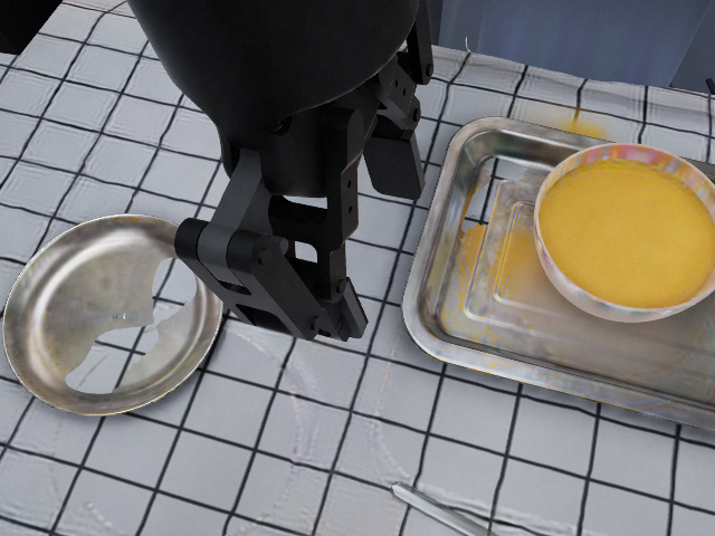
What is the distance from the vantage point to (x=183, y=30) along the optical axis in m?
0.18

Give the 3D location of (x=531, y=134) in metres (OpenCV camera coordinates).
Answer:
(0.121, -0.093, 0.540)

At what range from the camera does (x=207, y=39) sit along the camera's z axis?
18.0 centimetres

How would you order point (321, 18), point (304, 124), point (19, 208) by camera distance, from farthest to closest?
1. point (19, 208)
2. point (304, 124)
3. point (321, 18)

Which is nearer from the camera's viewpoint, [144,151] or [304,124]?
[304,124]

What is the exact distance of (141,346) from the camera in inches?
19.24

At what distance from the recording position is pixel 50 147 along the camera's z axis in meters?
0.56

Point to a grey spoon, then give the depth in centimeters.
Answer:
(397,489), 44.5 centimeters

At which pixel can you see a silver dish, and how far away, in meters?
(116, 274), 0.513 meters

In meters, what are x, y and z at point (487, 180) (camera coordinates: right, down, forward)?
(0.091, -0.061, 0.544)

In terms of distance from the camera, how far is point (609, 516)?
17.24 inches

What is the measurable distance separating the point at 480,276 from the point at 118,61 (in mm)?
325

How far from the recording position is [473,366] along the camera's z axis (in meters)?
0.46

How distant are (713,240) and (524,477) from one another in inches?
7.18

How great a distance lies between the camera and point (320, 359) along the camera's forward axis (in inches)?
19.07

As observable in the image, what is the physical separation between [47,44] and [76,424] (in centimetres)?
31.5

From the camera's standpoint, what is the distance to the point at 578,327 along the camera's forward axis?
49.0 centimetres

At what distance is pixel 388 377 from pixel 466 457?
66 mm

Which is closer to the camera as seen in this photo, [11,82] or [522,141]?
[522,141]
